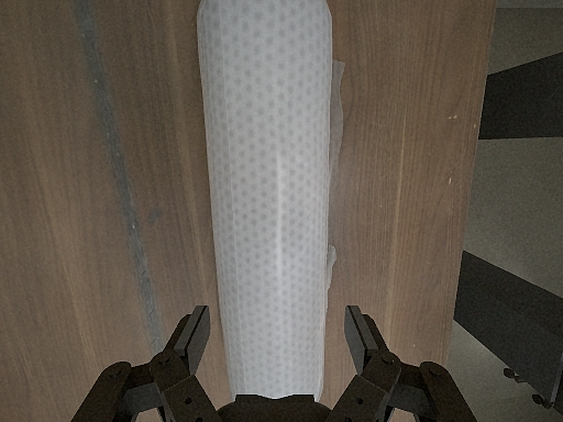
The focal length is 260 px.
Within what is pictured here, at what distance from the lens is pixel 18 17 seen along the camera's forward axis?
10.60 inches

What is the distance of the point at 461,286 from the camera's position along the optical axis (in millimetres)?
701

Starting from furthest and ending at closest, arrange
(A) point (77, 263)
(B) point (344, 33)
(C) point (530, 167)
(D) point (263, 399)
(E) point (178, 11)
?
1. (C) point (530, 167)
2. (A) point (77, 263)
3. (B) point (344, 33)
4. (E) point (178, 11)
5. (D) point (263, 399)

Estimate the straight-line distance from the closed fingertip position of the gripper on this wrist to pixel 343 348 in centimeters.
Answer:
31.0

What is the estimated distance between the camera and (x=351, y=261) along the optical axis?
0.379 metres

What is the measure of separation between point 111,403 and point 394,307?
40.1 cm

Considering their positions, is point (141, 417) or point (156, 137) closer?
point (156, 137)

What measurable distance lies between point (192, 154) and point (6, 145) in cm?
20.9

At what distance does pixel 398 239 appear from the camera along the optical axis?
37.8 cm

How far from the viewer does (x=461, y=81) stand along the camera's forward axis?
33.4 cm

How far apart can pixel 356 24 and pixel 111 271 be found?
1.445 ft

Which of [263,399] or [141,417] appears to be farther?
[141,417]

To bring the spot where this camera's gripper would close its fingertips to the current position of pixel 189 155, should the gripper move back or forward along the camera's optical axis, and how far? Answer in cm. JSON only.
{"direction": "forward", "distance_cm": 15.2}

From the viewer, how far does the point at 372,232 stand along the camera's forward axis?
0.371 meters

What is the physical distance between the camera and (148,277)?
352 mm

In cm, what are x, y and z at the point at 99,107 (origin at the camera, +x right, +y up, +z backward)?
(-21.0, 12.0, -29.7)

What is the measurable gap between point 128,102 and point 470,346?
2.098 metres

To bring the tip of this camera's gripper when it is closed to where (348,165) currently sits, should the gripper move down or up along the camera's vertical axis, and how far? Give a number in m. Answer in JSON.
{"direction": "up", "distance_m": 0.127}

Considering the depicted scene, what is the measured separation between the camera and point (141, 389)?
0.360ft

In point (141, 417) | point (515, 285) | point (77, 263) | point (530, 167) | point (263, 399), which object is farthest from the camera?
point (530, 167)

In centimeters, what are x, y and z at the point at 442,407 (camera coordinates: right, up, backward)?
(6.0, -7.3, -9.5)

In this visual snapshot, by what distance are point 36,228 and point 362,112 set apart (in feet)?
1.428

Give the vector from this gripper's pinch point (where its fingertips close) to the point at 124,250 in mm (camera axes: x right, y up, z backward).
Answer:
(-204, 14, -172)

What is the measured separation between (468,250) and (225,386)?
151.6cm

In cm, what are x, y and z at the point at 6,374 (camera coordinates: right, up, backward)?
(-38.9, -23.1, -36.3)

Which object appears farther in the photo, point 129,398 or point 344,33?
point 344,33

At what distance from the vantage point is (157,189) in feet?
1.068
